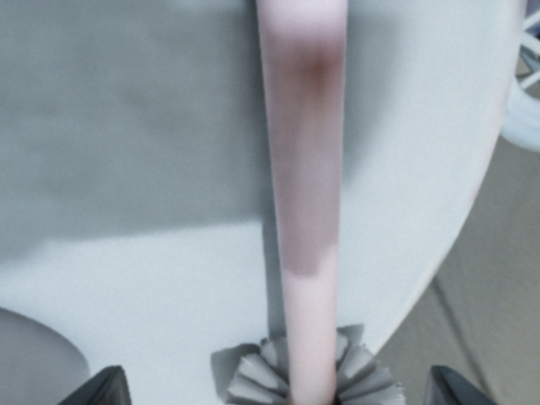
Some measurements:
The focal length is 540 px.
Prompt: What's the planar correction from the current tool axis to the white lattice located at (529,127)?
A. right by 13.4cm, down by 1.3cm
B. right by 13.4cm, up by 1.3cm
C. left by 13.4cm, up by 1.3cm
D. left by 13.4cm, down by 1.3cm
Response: A

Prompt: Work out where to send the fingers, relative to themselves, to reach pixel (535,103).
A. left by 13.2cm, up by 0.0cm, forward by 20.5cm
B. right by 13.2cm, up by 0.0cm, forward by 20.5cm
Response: B

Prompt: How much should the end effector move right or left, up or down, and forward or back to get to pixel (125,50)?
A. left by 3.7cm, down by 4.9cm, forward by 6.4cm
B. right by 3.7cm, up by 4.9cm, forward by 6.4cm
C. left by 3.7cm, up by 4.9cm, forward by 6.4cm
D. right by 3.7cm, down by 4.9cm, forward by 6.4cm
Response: C

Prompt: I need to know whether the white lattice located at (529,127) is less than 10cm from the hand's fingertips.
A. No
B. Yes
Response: A

